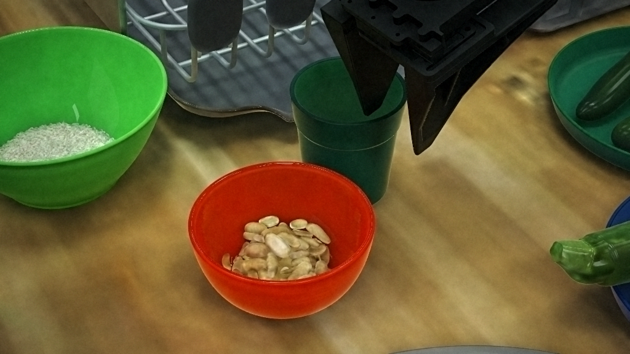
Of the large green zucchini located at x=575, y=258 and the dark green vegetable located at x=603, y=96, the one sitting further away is the dark green vegetable.
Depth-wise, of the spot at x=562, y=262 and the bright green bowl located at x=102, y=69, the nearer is the spot at x=562, y=262.
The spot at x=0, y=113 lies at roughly 29.5 in from the camera.
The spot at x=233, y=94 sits 30.3 in from the camera.
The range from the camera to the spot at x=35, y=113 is 30.0 in.
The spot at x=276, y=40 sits 32.4 in from the camera.
